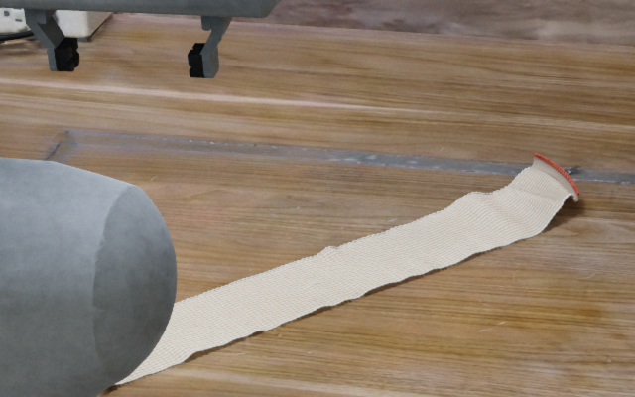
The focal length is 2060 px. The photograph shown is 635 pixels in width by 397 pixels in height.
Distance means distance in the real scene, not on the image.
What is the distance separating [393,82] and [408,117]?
0.08 meters

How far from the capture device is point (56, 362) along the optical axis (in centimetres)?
94.3

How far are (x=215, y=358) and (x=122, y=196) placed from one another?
1.921 feet

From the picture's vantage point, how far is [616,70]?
1.93m

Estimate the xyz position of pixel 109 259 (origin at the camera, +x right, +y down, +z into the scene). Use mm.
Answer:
(-94, 28, 932)

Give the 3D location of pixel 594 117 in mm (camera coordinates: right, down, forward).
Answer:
(248, -72, 1843)

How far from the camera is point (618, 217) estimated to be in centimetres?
168.0

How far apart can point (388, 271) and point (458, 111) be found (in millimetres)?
294

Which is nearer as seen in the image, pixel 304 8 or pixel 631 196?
pixel 631 196

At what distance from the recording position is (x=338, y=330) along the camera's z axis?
5.093ft

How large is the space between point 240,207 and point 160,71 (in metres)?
0.29

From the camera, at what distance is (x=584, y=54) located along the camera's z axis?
1.96 meters

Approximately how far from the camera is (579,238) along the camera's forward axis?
1.65 metres

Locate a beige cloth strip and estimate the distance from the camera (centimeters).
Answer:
[215, 310], 158.4 centimeters

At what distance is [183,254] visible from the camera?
166.6 centimetres

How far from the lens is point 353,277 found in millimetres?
1615

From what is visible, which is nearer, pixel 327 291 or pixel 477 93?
pixel 327 291

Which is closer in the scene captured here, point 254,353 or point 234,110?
point 254,353
